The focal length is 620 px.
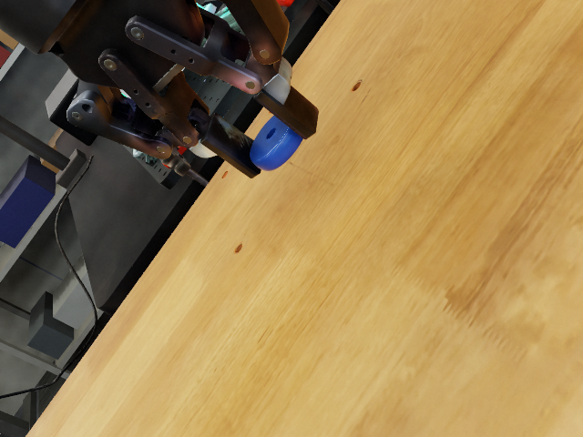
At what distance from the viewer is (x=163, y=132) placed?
0.344 metres

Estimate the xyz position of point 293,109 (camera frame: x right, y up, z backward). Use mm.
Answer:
(1, 56, -322)

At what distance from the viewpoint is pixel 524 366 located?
24.6 centimetres

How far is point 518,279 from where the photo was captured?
271 millimetres

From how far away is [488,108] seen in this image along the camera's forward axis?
35.2 cm

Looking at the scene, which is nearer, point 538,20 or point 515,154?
point 515,154

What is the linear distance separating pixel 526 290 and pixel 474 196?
0.071 metres

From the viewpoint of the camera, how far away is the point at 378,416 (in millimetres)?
289

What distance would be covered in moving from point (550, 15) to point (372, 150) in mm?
135

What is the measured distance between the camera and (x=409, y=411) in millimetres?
277

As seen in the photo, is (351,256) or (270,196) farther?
(270,196)

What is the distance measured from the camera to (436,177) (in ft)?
1.161

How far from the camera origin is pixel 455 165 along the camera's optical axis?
1.138 ft

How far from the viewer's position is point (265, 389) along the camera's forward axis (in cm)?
36.7

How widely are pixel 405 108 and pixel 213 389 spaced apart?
226mm

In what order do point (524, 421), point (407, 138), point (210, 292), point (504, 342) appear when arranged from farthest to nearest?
point (210, 292)
point (407, 138)
point (504, 342)
point (524, 421)

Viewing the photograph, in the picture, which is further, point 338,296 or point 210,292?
point 210,292

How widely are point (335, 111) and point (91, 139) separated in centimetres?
87.1

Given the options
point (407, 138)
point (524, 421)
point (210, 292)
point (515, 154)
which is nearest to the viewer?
point (524, 421)

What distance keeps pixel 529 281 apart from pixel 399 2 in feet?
1.079

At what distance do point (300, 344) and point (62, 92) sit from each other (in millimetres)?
1107

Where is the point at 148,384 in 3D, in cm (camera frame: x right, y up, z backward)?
(-11.2, -13.0, -48.6)

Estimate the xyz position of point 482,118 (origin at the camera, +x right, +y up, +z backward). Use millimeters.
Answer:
(108, 56, -352)
